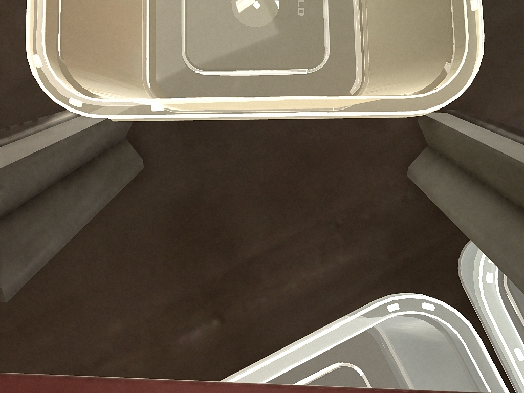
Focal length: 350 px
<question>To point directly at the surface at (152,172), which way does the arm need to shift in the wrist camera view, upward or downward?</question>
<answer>down</answer>
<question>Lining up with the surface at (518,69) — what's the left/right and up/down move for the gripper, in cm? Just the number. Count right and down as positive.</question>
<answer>[9.5, -1.7]</answer>
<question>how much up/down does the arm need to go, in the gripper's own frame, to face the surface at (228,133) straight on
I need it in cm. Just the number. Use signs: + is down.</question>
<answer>0.6</answer>
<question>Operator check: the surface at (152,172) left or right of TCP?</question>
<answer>left</answer>
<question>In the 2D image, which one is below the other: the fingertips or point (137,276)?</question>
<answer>point (137,276)</answer>
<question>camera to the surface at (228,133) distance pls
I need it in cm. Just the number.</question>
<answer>13.5</answer>
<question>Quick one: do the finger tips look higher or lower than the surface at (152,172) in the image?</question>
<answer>higher</answer>
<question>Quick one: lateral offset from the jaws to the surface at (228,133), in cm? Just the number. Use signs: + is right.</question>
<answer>-1.8</answer>
